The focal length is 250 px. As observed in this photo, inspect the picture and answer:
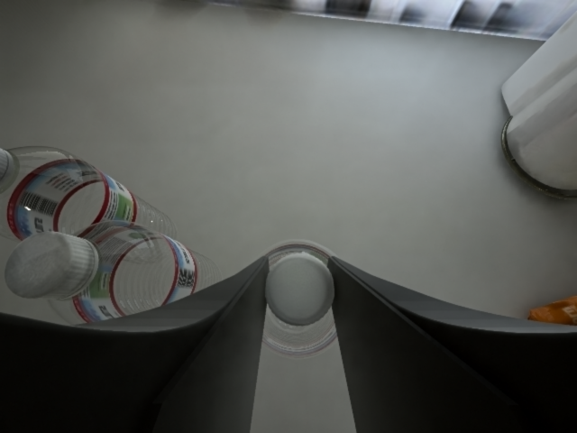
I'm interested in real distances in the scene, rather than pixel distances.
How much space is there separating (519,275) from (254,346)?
0.354 m

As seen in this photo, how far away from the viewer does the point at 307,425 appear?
25.1 centimetres

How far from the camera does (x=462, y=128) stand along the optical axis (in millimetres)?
352

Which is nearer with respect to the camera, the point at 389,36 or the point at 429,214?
the point at 429,214

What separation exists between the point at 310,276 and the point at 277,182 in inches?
9.42

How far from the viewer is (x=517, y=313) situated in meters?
0.281

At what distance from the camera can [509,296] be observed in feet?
0.940

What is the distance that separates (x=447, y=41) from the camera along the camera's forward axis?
40.0 centimetres

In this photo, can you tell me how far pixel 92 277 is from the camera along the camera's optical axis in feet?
0.377

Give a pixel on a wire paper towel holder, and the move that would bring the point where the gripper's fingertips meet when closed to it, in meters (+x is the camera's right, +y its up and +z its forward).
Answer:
(509,160), offset (0.279, 0.093, 0.205)

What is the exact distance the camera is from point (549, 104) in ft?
0.907

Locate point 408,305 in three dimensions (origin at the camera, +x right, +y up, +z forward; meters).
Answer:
(0.023, -0.017, 0.048)

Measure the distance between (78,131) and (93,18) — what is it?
220 mm

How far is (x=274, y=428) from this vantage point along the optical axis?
25.0 cm

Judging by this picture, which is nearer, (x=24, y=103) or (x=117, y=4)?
(x=24, y=103)

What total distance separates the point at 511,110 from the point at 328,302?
0.418 m

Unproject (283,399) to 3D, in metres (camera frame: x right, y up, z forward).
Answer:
(-0.005, -0.187, 0.257)

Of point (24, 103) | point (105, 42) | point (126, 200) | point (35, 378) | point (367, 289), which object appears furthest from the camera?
point (105, 42)
